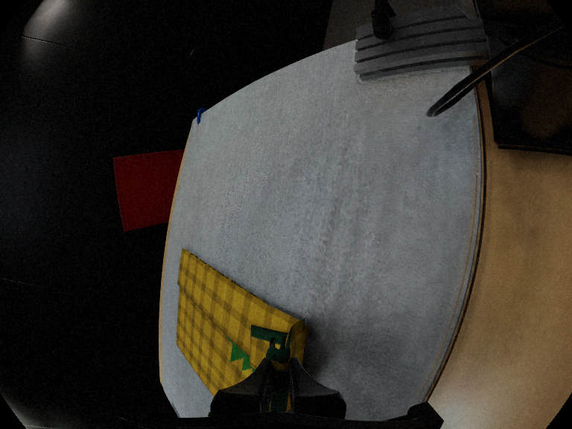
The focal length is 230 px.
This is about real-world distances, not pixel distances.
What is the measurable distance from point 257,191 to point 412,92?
0.757 ft

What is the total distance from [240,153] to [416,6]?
5.173 ft

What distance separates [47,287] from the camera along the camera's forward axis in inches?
20.46

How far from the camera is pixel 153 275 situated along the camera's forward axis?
85.5 cm

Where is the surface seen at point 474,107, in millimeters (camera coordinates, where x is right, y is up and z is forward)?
(158, 90, 135)

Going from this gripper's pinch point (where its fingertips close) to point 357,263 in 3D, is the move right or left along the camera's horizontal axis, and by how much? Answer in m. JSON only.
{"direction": "right", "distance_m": 0.068}

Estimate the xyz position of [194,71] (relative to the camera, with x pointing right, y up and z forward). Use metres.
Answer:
(-0.409, 0.637, 0.839)

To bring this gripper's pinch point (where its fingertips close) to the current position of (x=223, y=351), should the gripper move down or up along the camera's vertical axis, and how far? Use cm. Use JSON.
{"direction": "down", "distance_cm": 10.2}

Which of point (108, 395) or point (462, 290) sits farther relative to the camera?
point (108, 395)

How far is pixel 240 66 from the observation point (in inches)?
39.09

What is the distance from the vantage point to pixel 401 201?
7.01 inches

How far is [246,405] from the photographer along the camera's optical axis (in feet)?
0.25

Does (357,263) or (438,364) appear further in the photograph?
(357,263)

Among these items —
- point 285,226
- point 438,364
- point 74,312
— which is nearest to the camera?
point 438,364

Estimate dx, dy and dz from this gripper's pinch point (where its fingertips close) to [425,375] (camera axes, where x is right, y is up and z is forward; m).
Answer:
(0.116, -0.015, -0.015)

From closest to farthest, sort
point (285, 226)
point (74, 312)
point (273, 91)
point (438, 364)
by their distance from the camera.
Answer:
point (438, 364), point (285, 226), point (273, 91), point (74, 312)

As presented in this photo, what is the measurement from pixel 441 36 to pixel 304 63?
0.687ft

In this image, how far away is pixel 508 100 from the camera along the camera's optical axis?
88 mm

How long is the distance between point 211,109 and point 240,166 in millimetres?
271

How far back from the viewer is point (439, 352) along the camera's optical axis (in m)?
0.13

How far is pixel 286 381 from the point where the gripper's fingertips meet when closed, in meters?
0.02

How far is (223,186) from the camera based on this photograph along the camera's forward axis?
0.39 meters

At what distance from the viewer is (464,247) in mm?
135

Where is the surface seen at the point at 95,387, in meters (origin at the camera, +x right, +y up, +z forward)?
(-0.919, -0.836, 0.620)

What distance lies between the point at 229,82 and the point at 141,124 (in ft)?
1.53

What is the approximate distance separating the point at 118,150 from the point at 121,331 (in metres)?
0.76

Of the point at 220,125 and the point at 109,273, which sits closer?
the point at 220,125
